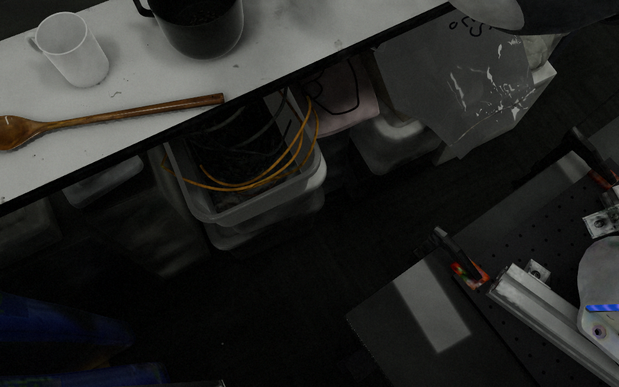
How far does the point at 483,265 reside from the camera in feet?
2.286

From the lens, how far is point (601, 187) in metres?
0.734

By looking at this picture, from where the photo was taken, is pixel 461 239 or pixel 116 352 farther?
pixel 116 352

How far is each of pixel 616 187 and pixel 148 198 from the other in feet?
2.546

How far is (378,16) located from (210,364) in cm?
107.5

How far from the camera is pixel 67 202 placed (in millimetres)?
1013

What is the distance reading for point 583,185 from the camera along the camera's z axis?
2.413 feet

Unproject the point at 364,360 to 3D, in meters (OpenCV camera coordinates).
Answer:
(0.148, 0.448, 1.343)

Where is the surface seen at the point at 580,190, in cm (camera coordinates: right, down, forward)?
(39.7, -0.5, 73.3)

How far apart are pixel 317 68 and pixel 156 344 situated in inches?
40.73

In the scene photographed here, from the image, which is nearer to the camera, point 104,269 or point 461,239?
point 461,239

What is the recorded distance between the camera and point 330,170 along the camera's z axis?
1426 mm

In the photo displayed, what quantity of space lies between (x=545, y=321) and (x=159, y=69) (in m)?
0.630

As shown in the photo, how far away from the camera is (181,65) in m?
0.739

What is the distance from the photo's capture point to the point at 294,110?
95.0 cm

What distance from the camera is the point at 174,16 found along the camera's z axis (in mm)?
761

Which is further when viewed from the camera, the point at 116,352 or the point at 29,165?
the point at 116,352
